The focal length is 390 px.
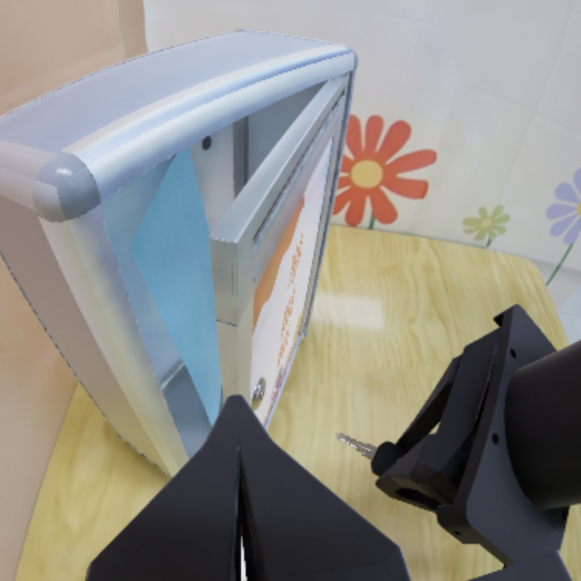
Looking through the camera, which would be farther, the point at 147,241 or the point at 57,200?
the point at 147,241

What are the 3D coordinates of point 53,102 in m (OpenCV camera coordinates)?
(-0.084, -0.075, 0.114)

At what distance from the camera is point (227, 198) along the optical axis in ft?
0.990

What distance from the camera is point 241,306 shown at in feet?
0.334

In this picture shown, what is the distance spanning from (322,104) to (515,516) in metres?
0.168

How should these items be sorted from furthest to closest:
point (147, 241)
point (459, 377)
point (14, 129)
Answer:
1. point (147, 241)
2. point (459, 377)
3. point (14, 129)

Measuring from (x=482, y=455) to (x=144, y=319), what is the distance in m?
0.236

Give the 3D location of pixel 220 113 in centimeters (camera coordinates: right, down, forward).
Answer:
(-2.1, -5.8, 11.6)

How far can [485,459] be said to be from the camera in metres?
0.103

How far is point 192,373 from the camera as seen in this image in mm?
235

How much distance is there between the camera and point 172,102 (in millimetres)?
105

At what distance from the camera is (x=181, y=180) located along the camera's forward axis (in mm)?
219

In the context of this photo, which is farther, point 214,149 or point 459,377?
point 214,149

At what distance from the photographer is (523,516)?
99 millimetres

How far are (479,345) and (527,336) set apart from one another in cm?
2.3

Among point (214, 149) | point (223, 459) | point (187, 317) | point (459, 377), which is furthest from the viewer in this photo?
point (214, 149)

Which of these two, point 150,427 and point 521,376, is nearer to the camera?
point 521,376

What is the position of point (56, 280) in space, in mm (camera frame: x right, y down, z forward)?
(-77, -6, 111)

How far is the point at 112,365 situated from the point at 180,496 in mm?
97

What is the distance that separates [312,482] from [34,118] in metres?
0.138

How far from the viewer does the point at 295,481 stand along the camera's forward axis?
6.1cm

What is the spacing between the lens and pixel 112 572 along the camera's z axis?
1.36 inches
